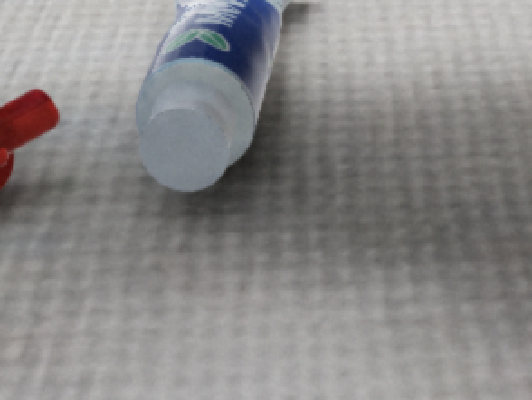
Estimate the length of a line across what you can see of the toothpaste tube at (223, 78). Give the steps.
Physical span ~ 3.6 cm
Edge pixels: (152, 58), (264, 90)
Span in pixels = sqrt((264 - 152)**2 + (90 - 58)**2) = 116 px
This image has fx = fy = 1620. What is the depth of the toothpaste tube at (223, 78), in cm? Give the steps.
Distance = focal length * physical span / span in pixels = 1620 * 3.6 / 116 = 50.3 cm
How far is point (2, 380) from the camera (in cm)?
41.1
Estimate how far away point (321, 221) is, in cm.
48.6
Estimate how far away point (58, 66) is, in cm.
59.0
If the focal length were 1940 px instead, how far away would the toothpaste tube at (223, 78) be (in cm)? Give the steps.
Distance = focal length * physical span / span in pixels = 1940 * 3.6 / 116 = 60.2 cm
